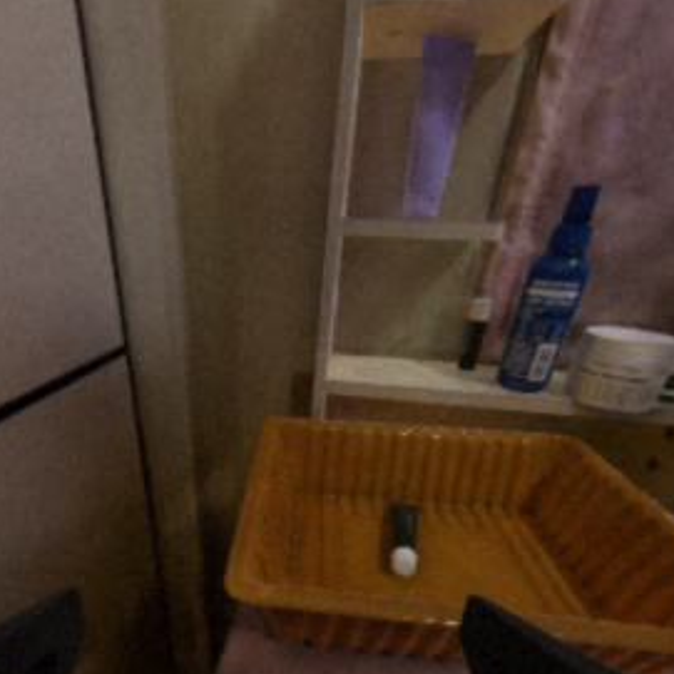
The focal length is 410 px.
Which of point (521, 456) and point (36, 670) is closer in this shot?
point (36, 670)

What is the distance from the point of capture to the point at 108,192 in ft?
1.304

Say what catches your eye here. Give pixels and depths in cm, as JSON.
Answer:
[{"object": "purple tube", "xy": [438, 83], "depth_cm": 37.1}, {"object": "white cream jar", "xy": [623, 381], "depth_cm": 35.4}, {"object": "orange tray", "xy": [327, 548], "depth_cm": 28.0}, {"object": "blue spray bottle", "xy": [535, 319], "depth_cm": 37.5}]

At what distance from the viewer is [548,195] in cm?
42.4

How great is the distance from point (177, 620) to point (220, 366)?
41.9 cm

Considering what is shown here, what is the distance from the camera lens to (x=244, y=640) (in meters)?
0.196

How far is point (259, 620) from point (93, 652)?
0.942 ft

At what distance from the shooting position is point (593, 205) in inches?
14.52

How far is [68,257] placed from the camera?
330 millimetres

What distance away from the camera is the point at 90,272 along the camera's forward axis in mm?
359

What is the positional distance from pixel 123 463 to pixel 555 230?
1.454ft

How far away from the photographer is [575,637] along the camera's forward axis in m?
0.168

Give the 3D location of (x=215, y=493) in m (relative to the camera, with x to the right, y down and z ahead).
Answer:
(-0.180, 0.230, 0.532)

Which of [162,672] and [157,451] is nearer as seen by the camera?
[157,451]

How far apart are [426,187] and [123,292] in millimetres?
293

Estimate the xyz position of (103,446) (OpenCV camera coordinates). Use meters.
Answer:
(-0.238, 0.110, 0.362)

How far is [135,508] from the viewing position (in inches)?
16.61

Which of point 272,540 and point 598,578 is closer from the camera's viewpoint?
point 272,540
